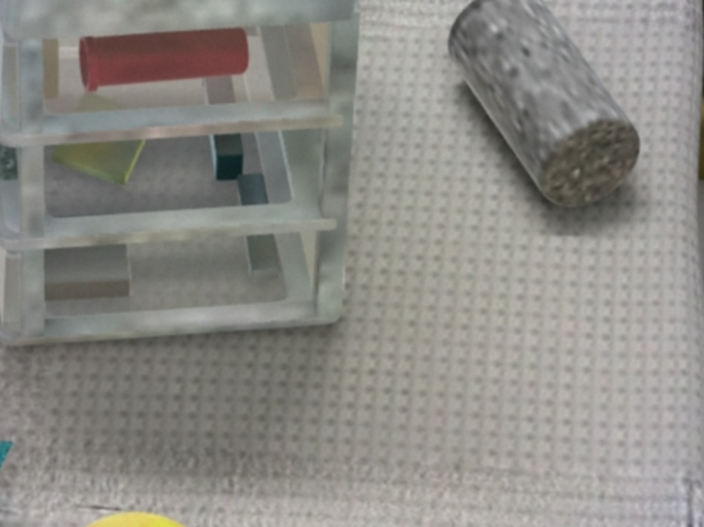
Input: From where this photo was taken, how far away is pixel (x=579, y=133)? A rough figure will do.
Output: 1.9 meters
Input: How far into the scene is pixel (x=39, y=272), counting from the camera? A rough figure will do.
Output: 1.8 meters
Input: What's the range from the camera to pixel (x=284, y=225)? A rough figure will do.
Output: 1.8 meters
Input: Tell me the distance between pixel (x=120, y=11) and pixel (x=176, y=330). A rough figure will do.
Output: 0.2 meters
